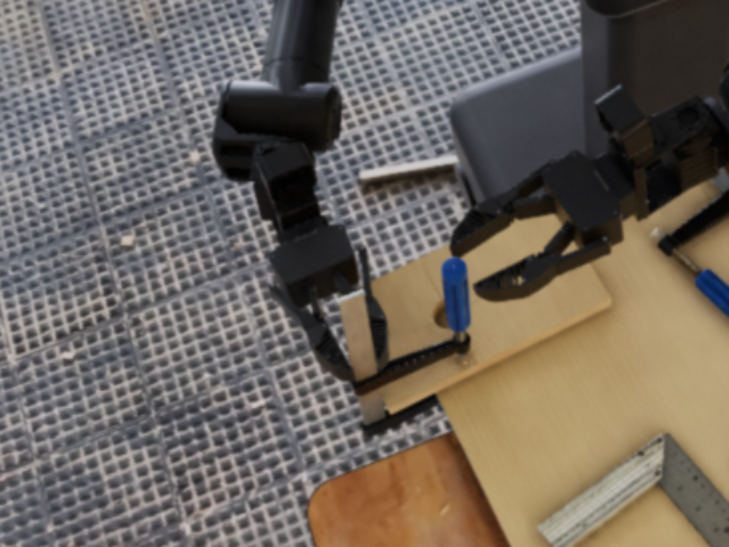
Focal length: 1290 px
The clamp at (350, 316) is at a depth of 115 cm.
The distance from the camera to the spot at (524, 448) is 128 cm.
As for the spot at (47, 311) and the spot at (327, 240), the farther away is the spot at (47, 311).
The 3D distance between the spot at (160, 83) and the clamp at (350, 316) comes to 162 cm.
